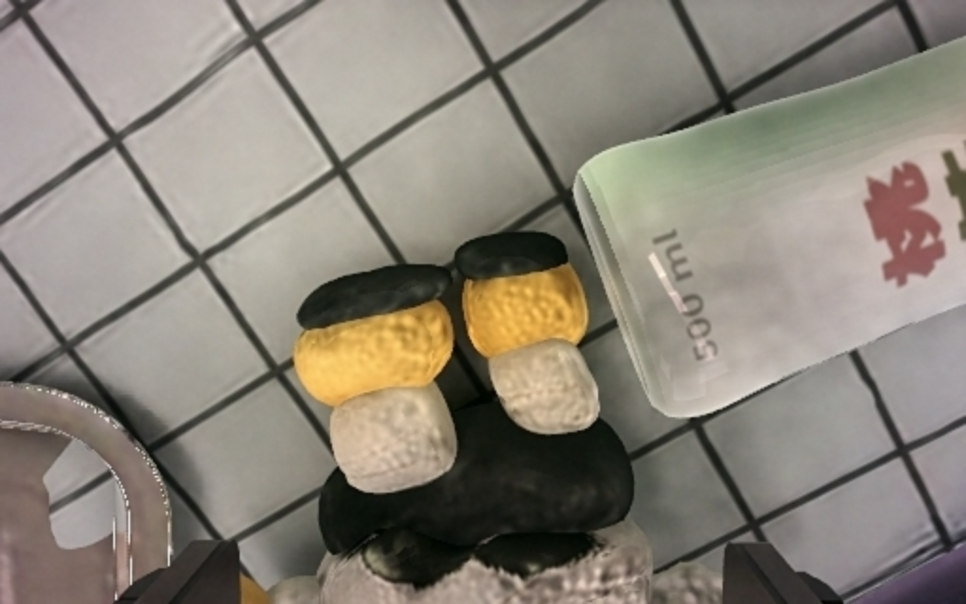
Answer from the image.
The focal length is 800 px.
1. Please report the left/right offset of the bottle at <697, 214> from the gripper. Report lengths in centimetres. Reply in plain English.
The lateral move that lines the hand up with the bottle at <697, 214> is 4.1cm right.
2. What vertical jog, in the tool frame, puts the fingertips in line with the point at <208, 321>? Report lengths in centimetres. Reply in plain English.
The gripper's vertical error to the point at <208, 321>, expressed in its own frame, is 3.8cm up.
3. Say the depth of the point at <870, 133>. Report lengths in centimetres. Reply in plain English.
The camera is separated from the point at <870, 133> by 15.4cm.
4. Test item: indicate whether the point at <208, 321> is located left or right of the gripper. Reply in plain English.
Relative to my fingers, the point at <208, 321> is on my left.
